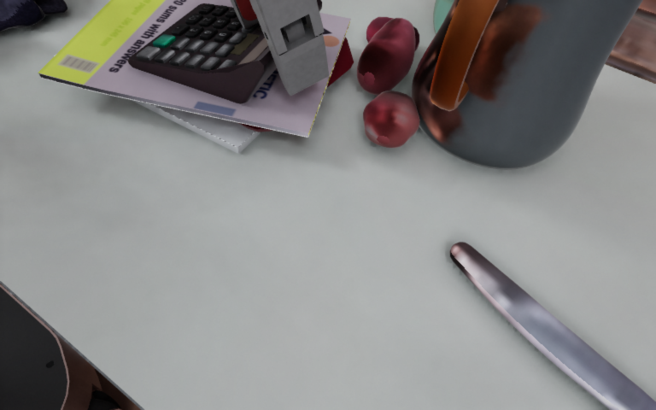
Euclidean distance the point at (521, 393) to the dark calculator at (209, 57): 34.5 cm
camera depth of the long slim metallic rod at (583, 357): 25.2 cm
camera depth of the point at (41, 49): 42.2 cm
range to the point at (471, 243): 32.6 cm
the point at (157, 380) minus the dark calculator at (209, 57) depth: -10.8 cm
